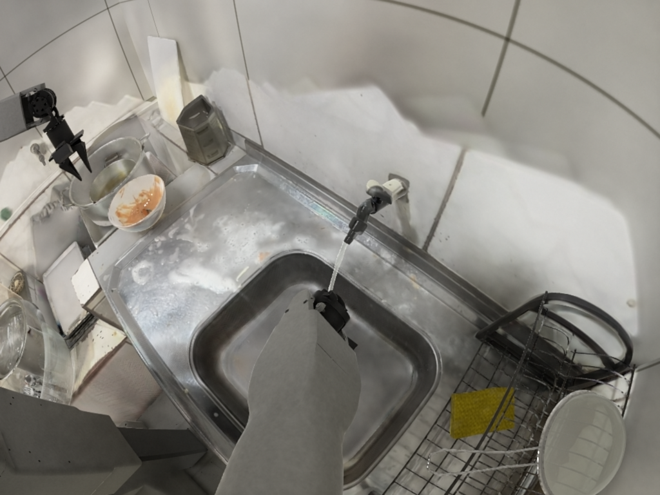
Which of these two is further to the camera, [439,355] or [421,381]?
[421,381]

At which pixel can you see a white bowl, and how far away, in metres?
(154, 193), 0.705 metres

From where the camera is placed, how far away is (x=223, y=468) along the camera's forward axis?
0.89m

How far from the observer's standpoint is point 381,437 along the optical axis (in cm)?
51.2

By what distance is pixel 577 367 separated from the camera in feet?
1.38

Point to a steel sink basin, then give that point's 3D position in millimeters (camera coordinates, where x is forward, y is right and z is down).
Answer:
(291, 266), at (681, -86, 43)

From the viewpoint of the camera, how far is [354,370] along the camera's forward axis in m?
0.32

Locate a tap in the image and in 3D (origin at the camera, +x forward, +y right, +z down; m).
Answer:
[357,225], at (0.437, 0.040, -0.031)

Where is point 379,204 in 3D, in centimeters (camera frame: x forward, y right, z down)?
(43.8, 7.2, -6.3)

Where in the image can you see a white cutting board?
[165,73]

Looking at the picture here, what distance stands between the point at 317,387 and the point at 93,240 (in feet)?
3.54

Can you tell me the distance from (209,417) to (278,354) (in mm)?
300

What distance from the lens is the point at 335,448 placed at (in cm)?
21.7

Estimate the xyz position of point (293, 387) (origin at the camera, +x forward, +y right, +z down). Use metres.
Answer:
(0.249, -0.032, 0.124)

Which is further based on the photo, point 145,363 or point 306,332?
point 145,363

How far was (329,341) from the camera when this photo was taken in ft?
1.02

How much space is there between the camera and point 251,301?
64.5 cm

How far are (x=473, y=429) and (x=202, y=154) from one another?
87.8 centimetres

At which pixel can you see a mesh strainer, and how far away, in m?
(576, 445), 0.199 m

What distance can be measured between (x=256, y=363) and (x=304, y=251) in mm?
353

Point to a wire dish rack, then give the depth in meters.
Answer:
(585, 305), 0.295 meters

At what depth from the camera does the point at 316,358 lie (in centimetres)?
27.2
